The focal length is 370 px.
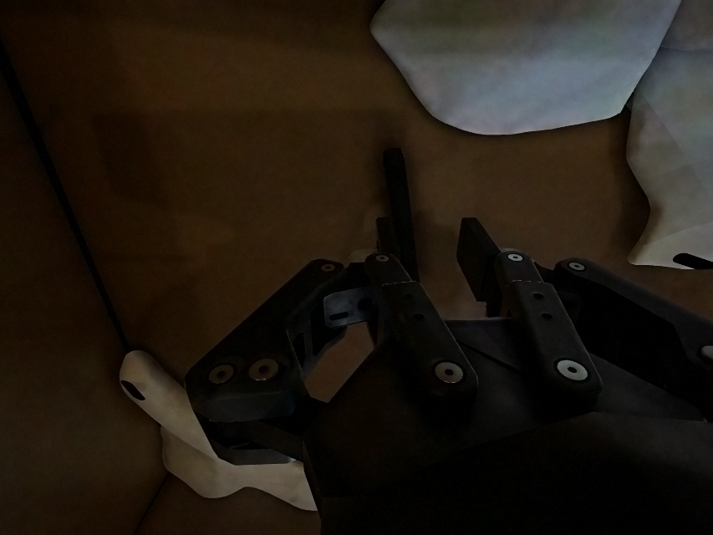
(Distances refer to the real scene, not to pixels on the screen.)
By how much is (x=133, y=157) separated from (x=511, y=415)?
0.675ft

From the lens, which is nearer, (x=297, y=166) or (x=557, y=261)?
(x=297, y=166)

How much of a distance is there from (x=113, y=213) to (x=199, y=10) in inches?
4.96

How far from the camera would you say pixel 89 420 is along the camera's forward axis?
27.9 centimetres

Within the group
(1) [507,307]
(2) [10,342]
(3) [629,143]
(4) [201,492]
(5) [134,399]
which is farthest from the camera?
(4) [201,492]

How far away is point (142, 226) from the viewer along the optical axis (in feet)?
0.720

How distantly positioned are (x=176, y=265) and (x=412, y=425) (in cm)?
20.3

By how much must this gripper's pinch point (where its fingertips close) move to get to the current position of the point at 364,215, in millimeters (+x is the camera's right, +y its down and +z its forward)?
(-27, -14, 31)

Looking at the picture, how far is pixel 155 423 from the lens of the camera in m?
0.387

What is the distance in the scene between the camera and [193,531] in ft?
1.280

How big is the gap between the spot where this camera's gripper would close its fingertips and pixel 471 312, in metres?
0.092

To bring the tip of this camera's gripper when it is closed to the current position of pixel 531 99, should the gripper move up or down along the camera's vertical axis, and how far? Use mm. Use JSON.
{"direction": "up", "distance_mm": 52}

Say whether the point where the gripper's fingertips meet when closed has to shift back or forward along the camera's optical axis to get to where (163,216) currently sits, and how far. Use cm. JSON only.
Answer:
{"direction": "forward", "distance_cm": 3.9}

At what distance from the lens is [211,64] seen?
164mm

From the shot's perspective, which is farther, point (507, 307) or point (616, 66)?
point (616, 66)

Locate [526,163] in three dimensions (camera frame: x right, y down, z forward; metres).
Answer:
(0.085, -0.052, 0.185)

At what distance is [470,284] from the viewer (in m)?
0.155

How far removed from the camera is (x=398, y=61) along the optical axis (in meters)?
0.157

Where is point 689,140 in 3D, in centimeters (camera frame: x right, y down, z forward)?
(13.5, -5.2, 14.9)

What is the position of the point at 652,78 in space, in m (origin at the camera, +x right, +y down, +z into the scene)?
(0.114, -0.073, 0.141)

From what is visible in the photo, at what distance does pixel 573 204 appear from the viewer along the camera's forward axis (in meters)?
0.193

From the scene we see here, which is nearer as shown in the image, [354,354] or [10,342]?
[10,342]

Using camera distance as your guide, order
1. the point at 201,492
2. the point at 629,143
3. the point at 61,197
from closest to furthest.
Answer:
the point at 629,143
the point at 61,197
the point at 201,492

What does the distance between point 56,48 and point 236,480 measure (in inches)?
14.13

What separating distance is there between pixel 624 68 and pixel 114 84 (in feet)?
0.687

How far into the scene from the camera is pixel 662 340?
0.097m

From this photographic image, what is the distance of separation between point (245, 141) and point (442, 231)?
11.3cm
